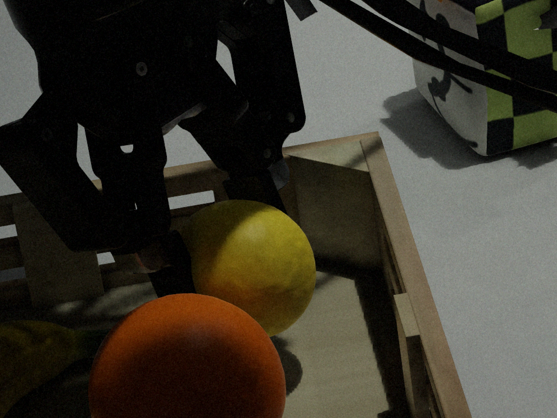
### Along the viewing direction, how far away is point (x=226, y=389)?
The camera sees point (x=226, y=389) at a depth of 949 mm.

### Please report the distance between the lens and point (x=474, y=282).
From where the picture was taken, point (x=474, y=282) is about 1099 mm away.

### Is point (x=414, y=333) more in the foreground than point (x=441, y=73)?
yes

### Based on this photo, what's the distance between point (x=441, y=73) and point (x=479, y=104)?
Taking depth into account, point (x=441, y=73) and point (x=479, y=104) are 29 mm apart.

